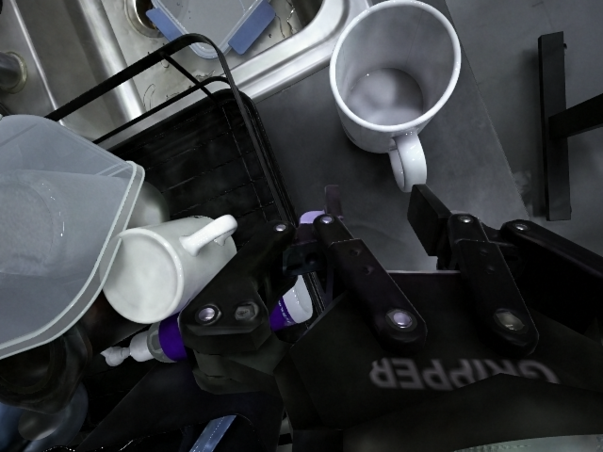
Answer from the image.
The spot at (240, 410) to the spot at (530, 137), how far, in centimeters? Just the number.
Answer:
124.7
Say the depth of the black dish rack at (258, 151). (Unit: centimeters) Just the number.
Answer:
21.0
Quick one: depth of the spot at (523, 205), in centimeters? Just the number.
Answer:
28.9
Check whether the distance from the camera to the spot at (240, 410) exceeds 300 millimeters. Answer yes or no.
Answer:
No
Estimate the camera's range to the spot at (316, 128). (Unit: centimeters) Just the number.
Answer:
32.2
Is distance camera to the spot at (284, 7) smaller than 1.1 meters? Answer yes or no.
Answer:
Yes
